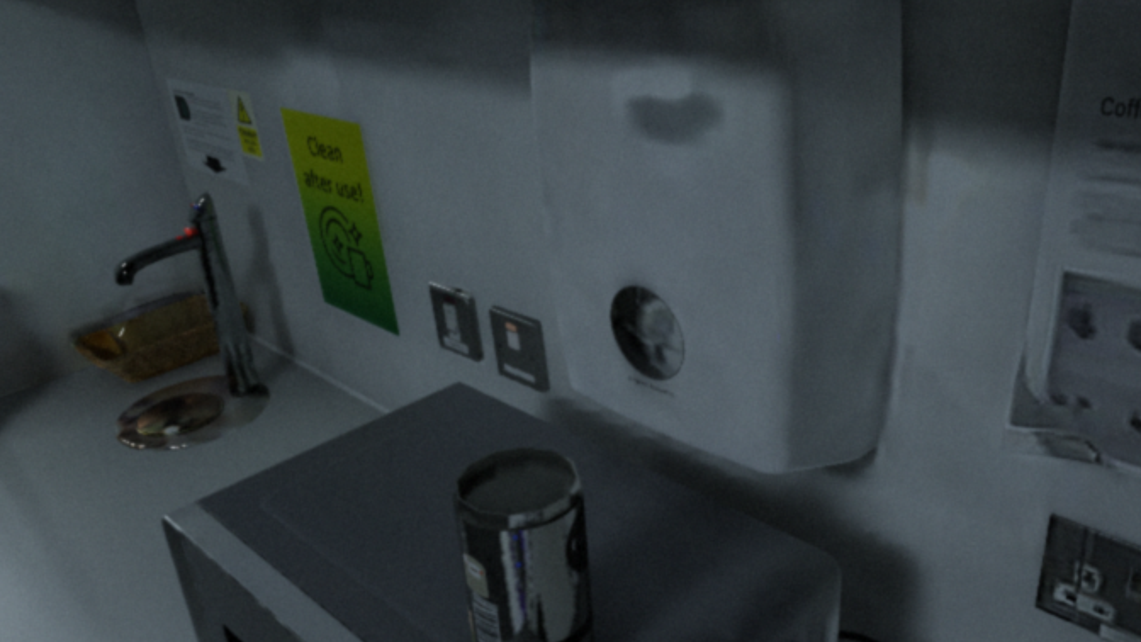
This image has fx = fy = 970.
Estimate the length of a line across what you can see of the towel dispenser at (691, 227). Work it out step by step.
Real size ≈ 26.5 cm
Edge pixels: (545, 224), (897, 233)
Apparent size = √((897 - 545)² + (233 - 224)²) = 352 px
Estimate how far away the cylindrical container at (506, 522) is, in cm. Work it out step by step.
Real size ≈ 7.0 cm
Edge pixels: (463, 581), (589, 571)
Apparent size = √((589 - 463)² + (581 - 571)²) = 126 px
Depth = focal length × real size / apparent size = 970 × 7.0 / 126 = 53.9 cm
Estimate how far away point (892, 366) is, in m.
0.740
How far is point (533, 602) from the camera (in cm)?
52.9
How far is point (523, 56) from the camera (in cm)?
91.6
